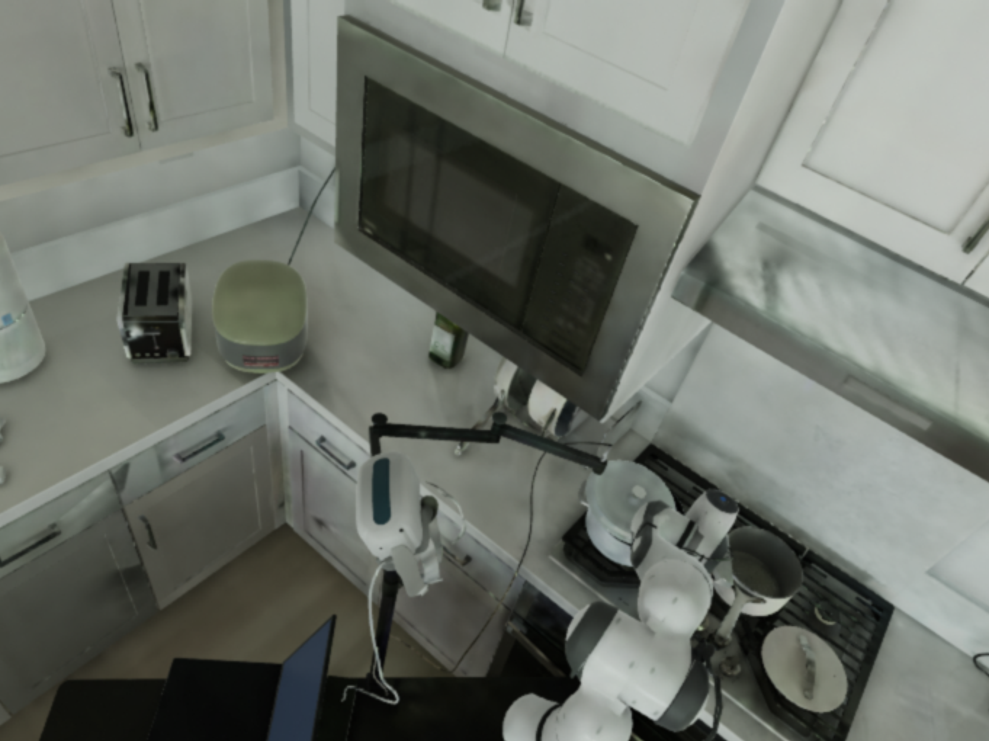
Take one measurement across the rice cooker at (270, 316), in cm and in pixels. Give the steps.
Actual span ≈ 24.8 cm
Edge pixels: (212, 316), (307, 316)
Apparent span = 307 - 212 = 95 px
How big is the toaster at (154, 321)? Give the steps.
Actual span ≈ 29.4 cm
Edge pixels: (154, 263), (154, 362)
Apparent span = 362 - 263 = 99 px
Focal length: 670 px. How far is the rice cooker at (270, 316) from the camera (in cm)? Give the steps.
Depth = focal length * actual span / apparent span = 670 * 24.8 / 95 = 174.9 cm
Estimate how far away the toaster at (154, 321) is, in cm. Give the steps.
Depth = focal length * actual span / apparent span = 670 * 29.4 / 99 = 199.0 cm
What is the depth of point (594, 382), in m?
1.28
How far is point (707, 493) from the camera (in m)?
1.34
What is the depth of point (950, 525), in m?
1.60
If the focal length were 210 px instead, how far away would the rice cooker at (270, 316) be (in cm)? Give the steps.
Depth = focal length * actual span / apparent span = 210 * 24.8 / 95 = 54.8 cm
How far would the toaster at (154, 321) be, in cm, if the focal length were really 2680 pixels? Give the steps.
Depth = focal length * actual span / apparent span = 2680 * 29.4 / 99 = 795.9 cm
